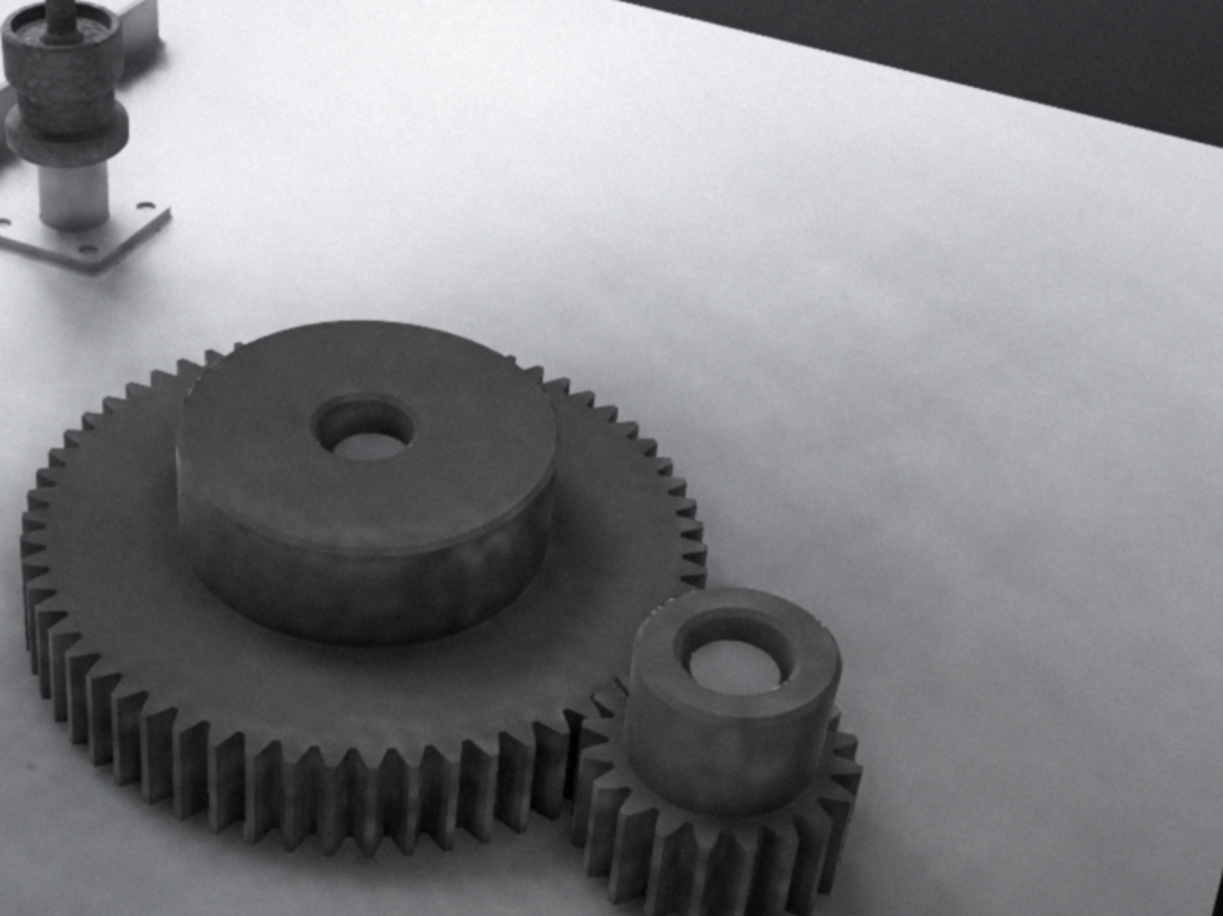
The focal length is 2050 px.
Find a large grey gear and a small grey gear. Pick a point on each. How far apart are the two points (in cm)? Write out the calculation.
Large grey gear: pixel (528, 516), depth ≈ 17.5 cm
Small grey gear: pixel (700, 809), depth ≈ 15.8 cm
Difference across the image ≈ 2.4 cm
Depth difference = 17.5 − 15.8 = 1.7 cm
Straight-line distance = √(difference across the image² + depth difference²) = √(2.4² + 1.7²) = 2.9 cm
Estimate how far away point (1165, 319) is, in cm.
24.2
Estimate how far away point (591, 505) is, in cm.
19.1
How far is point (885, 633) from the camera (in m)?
0.193
